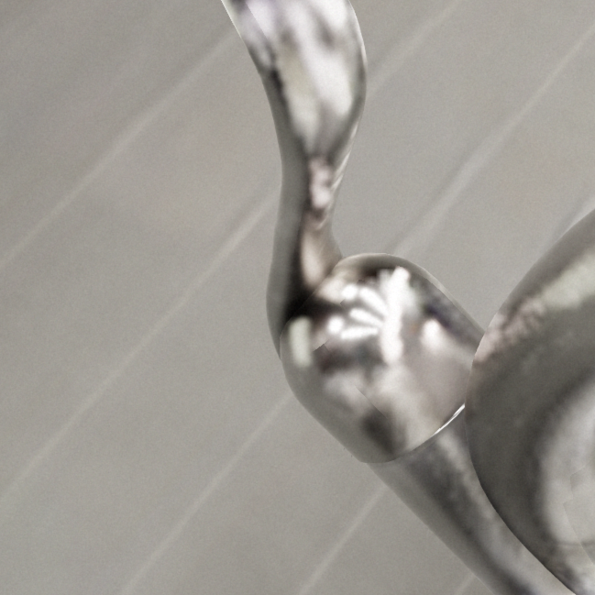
The spot at pixel (257, 78) and the tap spout at (550, 480) differ in depth, and the closer of them is the tap spout at (550, 480).
Looking through the camera, the tap handle at (396, 368) is about 228 millimetres away.
The distance of the tap spout at (550, 480) from the tap handle at (396, 368) is about 39 millimetres.
From the lens, the spot at pixel (509, 46) is about 413 millimetres away.
The distance from the camera to the spot at pixel (2, 524) is 329 millimetres.
Of the spot at pixel (11, 426) and the spot at pixel (402, 438), the one with the larger depth is the spot at pixel (11, 426).
The distance separating the spot at pixel (2, 524) and the spot at pixel (402, 438) is roughly 150 millimetres.
The z-distance from the camera to the spot at pixel (153, 220) is 354 millimetres.
